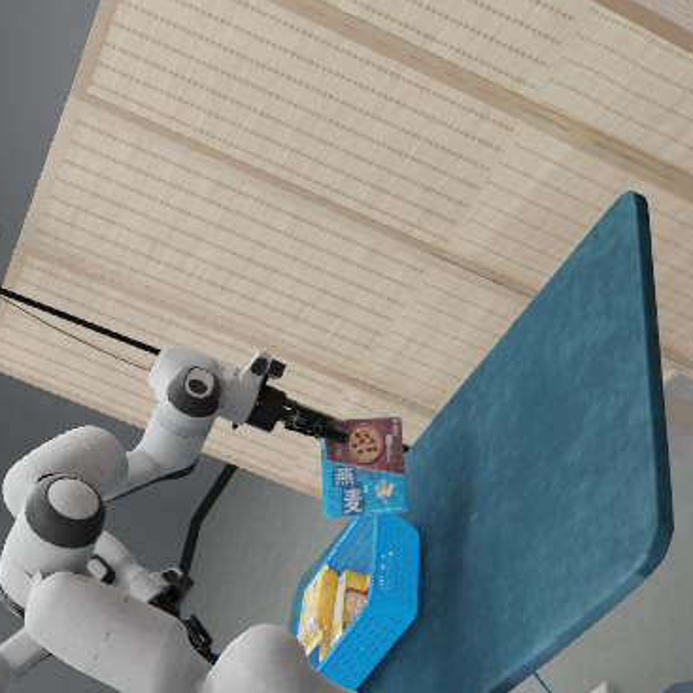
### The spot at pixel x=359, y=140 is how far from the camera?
2.55 m

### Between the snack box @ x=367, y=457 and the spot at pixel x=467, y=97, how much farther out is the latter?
0.39 m

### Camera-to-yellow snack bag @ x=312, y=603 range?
2.24 m

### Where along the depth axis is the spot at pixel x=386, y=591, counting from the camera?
2.02 m

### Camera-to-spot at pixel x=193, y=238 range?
2.86 m

